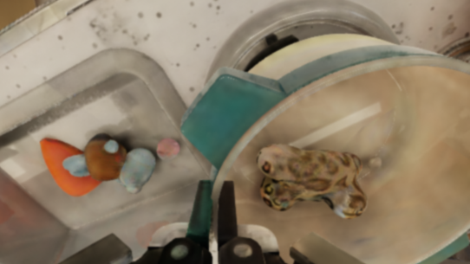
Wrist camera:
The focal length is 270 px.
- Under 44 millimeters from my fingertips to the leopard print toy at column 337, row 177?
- no
